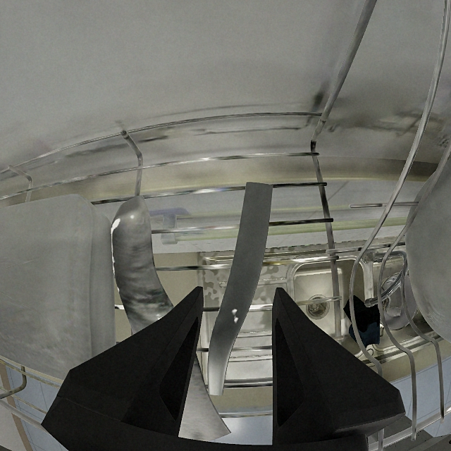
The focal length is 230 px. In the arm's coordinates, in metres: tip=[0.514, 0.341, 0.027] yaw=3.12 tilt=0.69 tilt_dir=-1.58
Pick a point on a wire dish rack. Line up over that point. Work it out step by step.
Wire dish rack: at (361, 29)
Where the gripper would land: (238, 292)
Error right in the image ≈ 0.048 m
Error up in the image ≈ 0.112 m
Image right, in the arm's axes = (cos(yaw), sin(yaw)) = (cos(3.12), sin(3.12)) = (-1.000, 0.022)
Image up, in the arm's axes = (-sin(yaw), cos(yaw)) = (-0.022, -1.000)
Move = error right × image right + error up × image up = 0.048 × (-1.000, 0.022) + 0.112 × (-0.022, -1.000) = (-0.050, -0.111) m
Goal = tip + move = (0.514, 0.341) + (-0.050, -0.111) = (0.464, 0.230) m
Length of the move = √((-0.050)² + (-0.111)²) = 0.122 m
Already lined up (within 0.02 m)? 0.122 ≥ 0.02, so no
